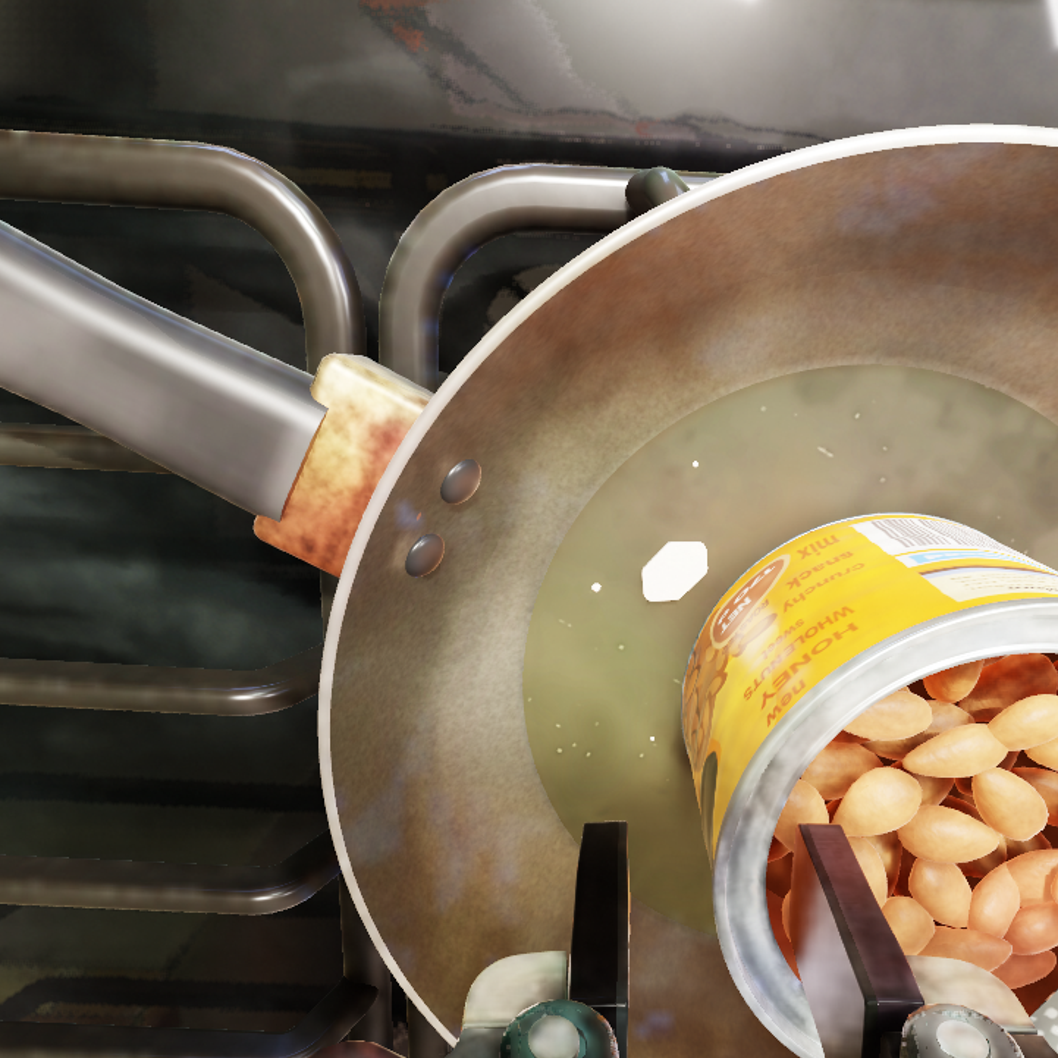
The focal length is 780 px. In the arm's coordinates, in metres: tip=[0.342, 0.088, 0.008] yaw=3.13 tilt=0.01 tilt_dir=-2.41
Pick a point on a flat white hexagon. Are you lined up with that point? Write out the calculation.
Flat white hexagon: pixel (675, 574)
Going straight down, the gripper lands at: (678, 722)
Gap right in the image ≈ -0.001 m
Gap up in the image ≈ 0.035 m
Image right, in the arm's axes = (cos(yaw), sin(yaw)) = (cos(3.13), sin(3.13)) = (-1.000, 0.012)
Image up, in the arm's axes = (-sin(yaw), cos(yaw)) = (-0.012, -1.000)
Move = gap right · image right + gap up · image up = -0.001 · (-1.000, 0.012) + 0.035 · (-0.012, -1.000) = (0.001, -0.035) m
Target = tip + move = (0.342, 0.088) + (0.001, -0.035) = (0.343, 0.053) m
Distance to move = √(0.001² + (-0.035)²) = 0.035 m
Lined up (within 0.02 m)? 0.035 ≥ 0.02, so no
